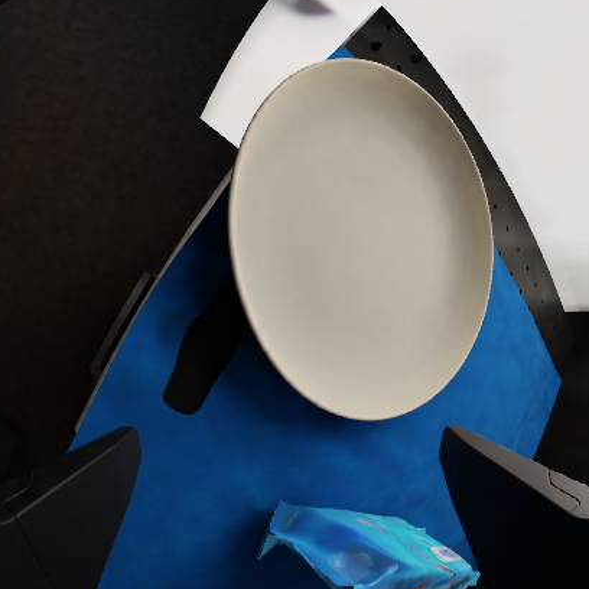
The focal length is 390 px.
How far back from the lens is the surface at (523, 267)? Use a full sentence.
The surface at (523, 267) appears at a camera distance of 35.0 cm.
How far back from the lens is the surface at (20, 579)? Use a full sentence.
The surface at (20, 579) appears at a camera distance of 4.2 cm.
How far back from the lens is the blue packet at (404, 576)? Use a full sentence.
The blue packet at (404, 576) appears at a camera distance of 15.2 cm.
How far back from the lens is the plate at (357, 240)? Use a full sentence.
The plate at (357, 240) appears at a camera distance of 21.9 cm.
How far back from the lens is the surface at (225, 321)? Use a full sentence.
The surface at (225, 321) appears at a camera distance of 18.2 cm.
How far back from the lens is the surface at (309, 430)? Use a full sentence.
The surface at (309, 430) appears at a camera distance of 20.9 cm.
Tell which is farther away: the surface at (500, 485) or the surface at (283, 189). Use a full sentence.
In terms of distance to the camera, between the surface at (500, 485) and the surface at (283, 189) the larger belongs to the surface at (283, 189).
